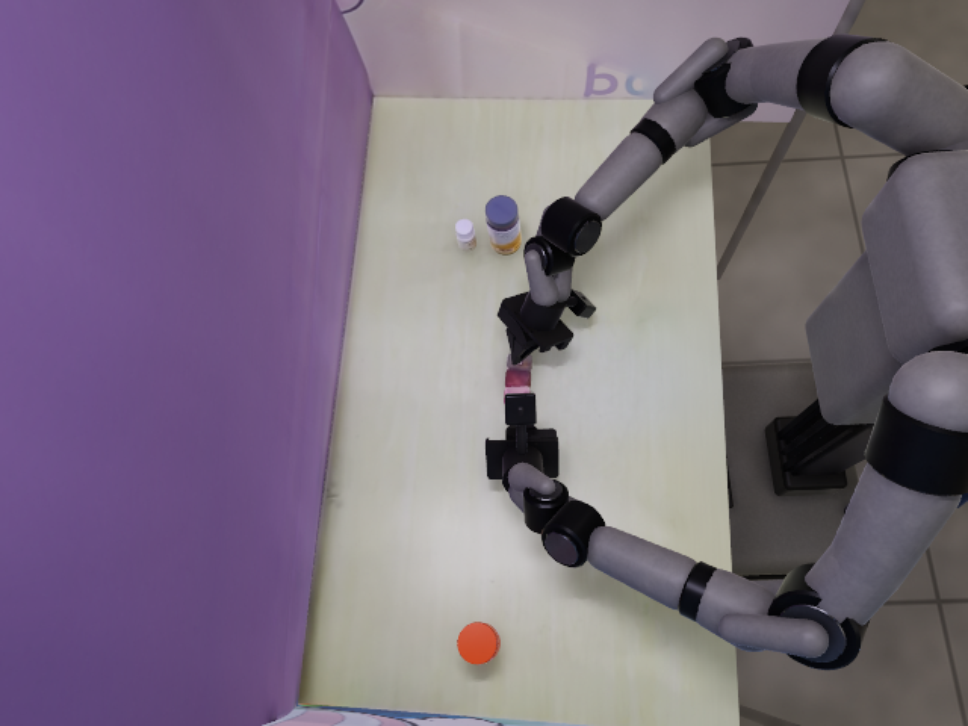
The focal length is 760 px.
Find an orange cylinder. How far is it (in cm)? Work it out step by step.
Position in the image: (480, 651)
Opposite edges: (467, 624), (486, 662)
Apparent size = sqrt((486 - 467)^2 + (662 - 624)^2) = 42 px
Physical size ≈ 5.2 cm
Distance from the camera = focal length * physical size / apparent size = 760 * 5.2 / 42 = 94.1 cm
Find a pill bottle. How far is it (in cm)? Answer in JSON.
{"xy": [508, 236], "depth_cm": 122.6}
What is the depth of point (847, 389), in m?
0.97
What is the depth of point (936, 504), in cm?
65.5
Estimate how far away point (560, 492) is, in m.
0.96
